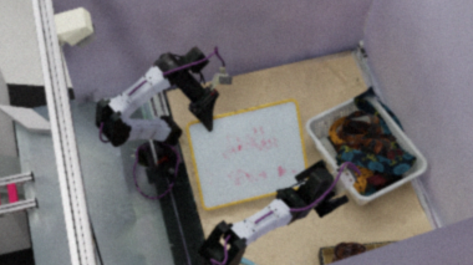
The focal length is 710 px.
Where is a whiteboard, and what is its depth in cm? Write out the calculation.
Position in the image: (237, 143)
Edges: (194, 167), (303, 142)
Size in pixels = √((303 - 194)² + (167 - 142)²) = 112 px
Actual size ≈ 35.6 cm
Distance from the camera = focal length · actual size / size in pixels = 710 · 35.6 / 112 = 225.7 cm
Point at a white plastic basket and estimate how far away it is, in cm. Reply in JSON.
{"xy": [391, 123], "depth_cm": 232.3}
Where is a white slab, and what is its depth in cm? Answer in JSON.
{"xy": [32, 123], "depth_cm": 246.3}
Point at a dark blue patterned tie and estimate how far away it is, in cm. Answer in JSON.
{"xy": [380, 161], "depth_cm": 225.8}
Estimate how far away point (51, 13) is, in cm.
140.4
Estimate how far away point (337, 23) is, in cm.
246.4
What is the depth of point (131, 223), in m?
2.30
